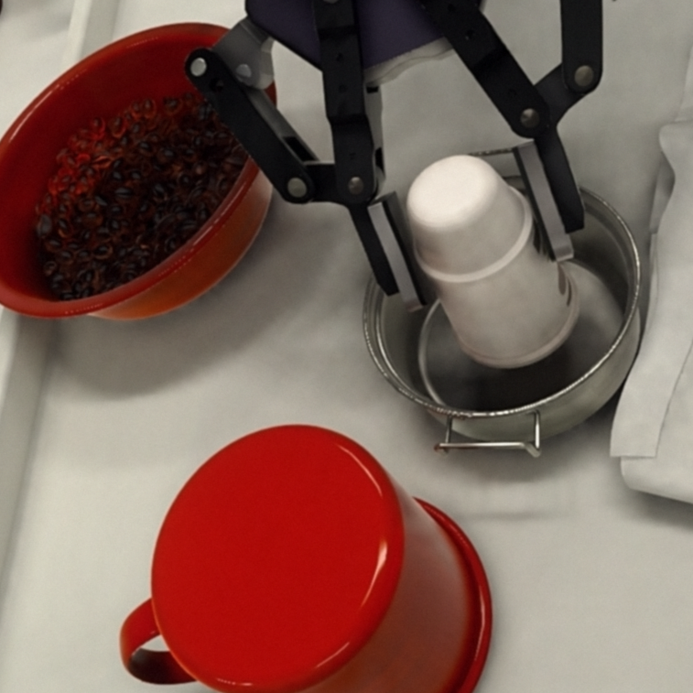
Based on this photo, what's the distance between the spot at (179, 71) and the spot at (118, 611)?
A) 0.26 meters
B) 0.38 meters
A
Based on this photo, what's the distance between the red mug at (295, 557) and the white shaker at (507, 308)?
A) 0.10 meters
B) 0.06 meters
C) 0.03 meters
A
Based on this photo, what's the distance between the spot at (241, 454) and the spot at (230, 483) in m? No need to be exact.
0.01 meters
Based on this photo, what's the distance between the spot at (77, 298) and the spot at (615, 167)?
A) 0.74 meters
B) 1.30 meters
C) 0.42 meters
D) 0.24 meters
D
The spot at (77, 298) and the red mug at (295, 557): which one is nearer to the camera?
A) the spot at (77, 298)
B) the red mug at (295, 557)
B
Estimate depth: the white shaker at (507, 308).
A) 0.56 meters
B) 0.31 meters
B
